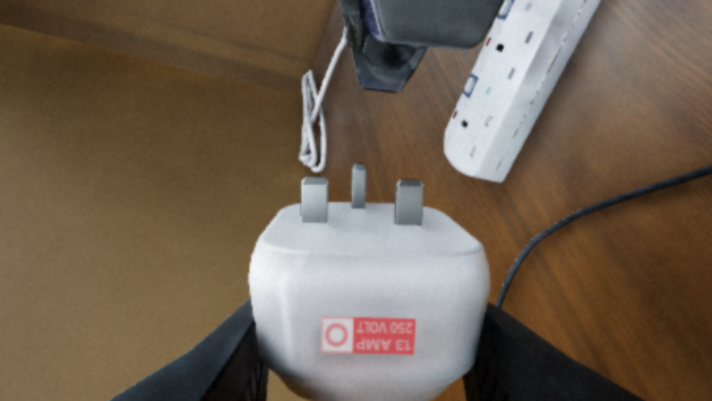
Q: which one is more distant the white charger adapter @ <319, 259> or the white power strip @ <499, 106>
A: white power strip
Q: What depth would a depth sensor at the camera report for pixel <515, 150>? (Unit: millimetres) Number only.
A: 302
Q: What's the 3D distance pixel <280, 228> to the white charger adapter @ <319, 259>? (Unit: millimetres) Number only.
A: 21
